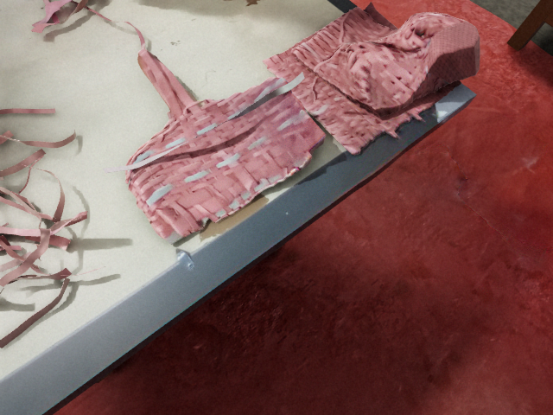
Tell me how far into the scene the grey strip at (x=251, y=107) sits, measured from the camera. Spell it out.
thirty-six centimetres
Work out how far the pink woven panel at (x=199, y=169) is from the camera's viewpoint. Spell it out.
thirty-five centimetres
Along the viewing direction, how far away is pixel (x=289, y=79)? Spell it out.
forty-five centimetres
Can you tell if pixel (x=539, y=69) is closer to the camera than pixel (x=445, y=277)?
no
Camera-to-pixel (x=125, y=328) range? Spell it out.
twenty-nine centimetres
